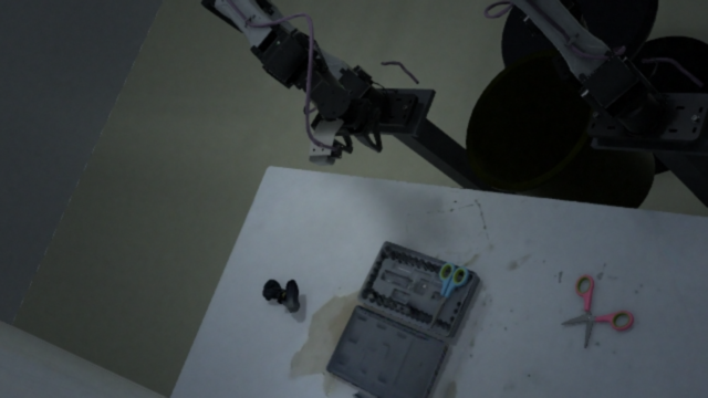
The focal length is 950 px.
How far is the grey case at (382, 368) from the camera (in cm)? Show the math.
Physical size ≈ 13.9 cm
Edges: (372, 394), (401, 323)
Apparent size = √((401 − 372)² + (394 − 323)²) = 77 px
Depth = focal length × physical size / apparent size = 950 × 13.9 / 77 = 171.5 cm
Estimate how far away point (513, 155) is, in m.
2.001
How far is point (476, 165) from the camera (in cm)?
188.4
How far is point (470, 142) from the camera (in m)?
1.919
